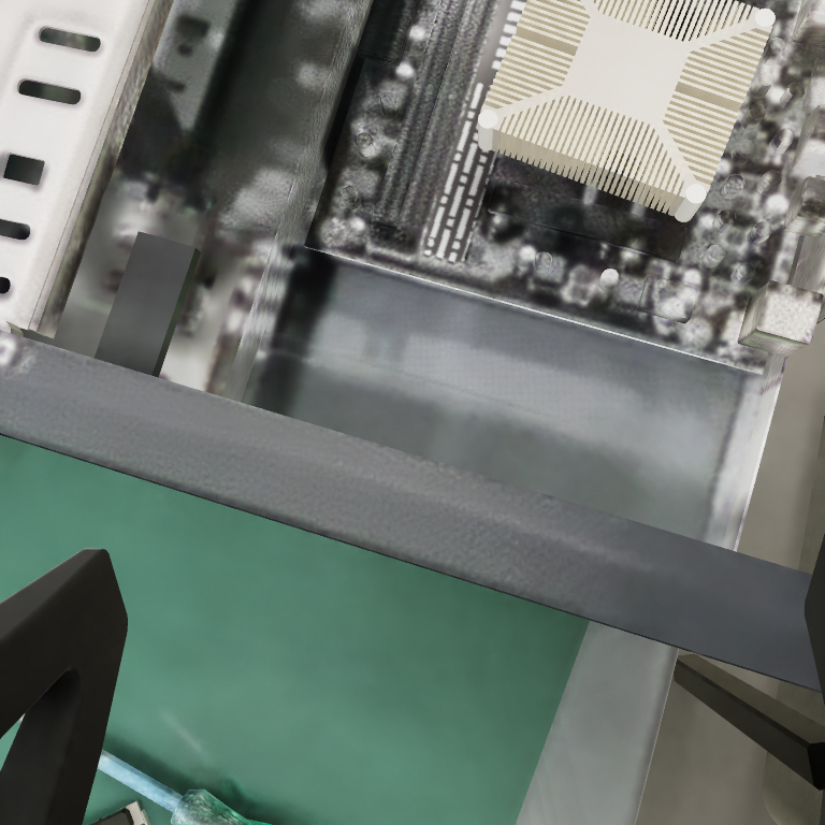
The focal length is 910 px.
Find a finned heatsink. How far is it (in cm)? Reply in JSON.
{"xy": [582, 106], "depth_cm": 29.2}
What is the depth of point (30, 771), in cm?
10.2
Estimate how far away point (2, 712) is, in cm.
9.0
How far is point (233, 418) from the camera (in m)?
0.170
